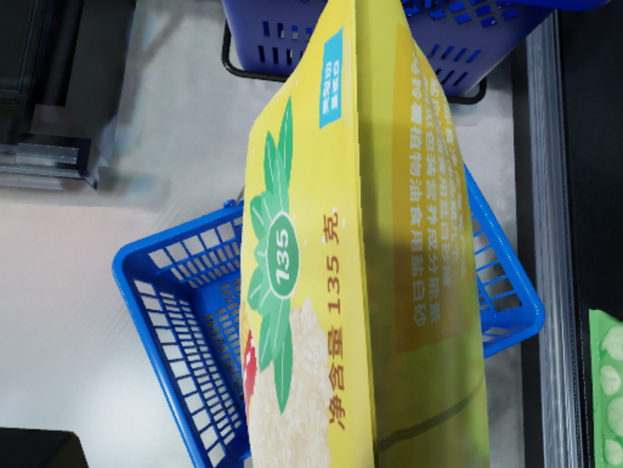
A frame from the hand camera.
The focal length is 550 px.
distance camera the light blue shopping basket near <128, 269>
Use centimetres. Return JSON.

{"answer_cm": 59.3}

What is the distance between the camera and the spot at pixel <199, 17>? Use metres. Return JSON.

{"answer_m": 0.871}

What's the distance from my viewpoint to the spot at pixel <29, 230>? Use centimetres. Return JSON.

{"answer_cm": 76.9}

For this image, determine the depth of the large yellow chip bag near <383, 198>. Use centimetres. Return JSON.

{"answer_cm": 10.8}

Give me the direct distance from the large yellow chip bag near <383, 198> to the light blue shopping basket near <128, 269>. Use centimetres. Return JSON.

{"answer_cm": 52.9}

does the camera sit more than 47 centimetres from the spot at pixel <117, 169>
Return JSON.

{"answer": true}

